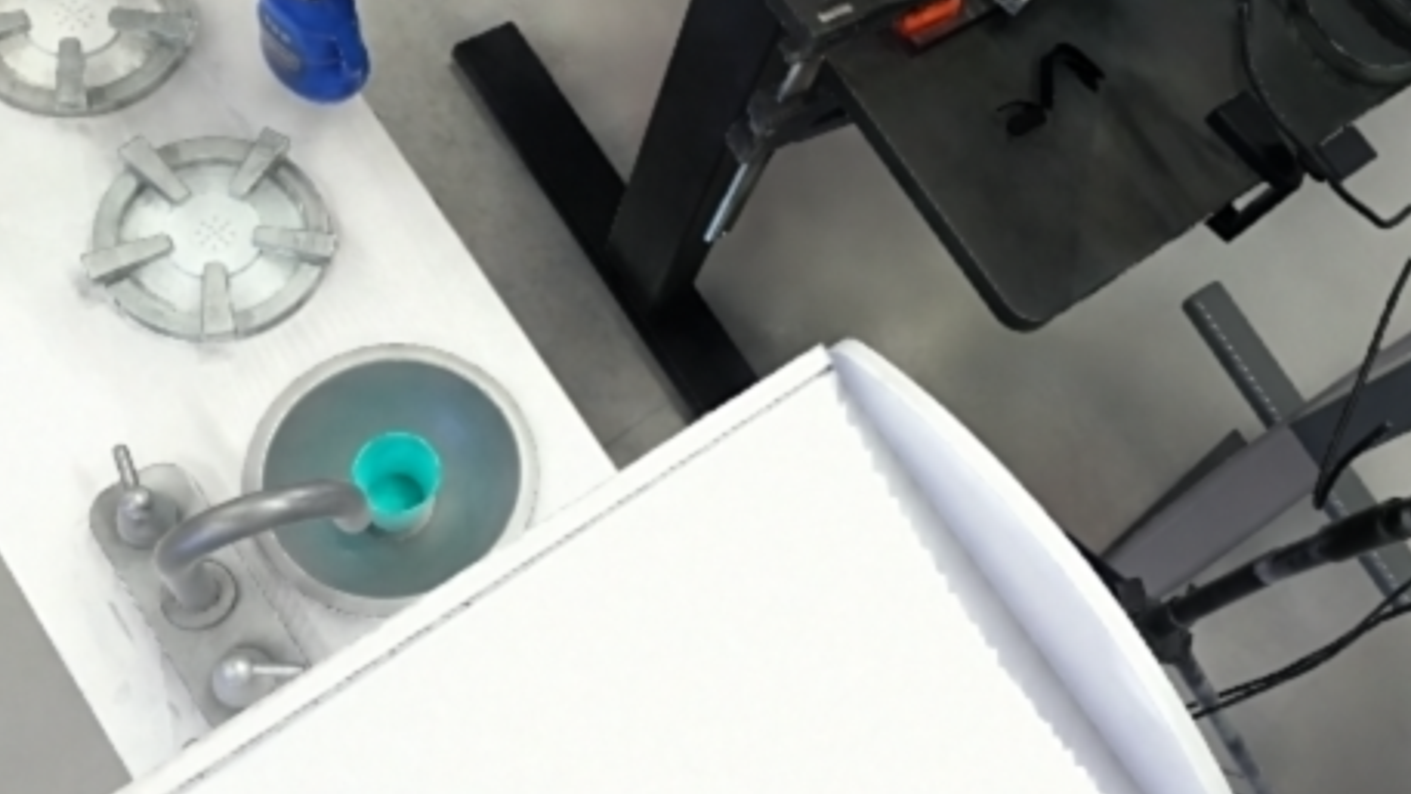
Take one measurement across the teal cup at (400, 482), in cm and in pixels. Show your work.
True span ~ 5.5 cm
Endpoints: (379, 436), (417, 518)
Span in pixels = sqrt((417 - 379)**2 + (518 - 436)**2) = 90 px
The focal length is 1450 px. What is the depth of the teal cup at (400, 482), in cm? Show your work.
Distance from the camera = focal length * true span / span in pixels = 1450 * 5.5 / 90 = 88.6 cm
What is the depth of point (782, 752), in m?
0.481
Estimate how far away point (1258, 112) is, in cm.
80.1
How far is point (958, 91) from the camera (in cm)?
76.5
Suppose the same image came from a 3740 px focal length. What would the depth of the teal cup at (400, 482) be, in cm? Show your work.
Distance from the camera = focal length * true span / span in pixels = 3740 * 5.5 / 90 = 228.6 cm
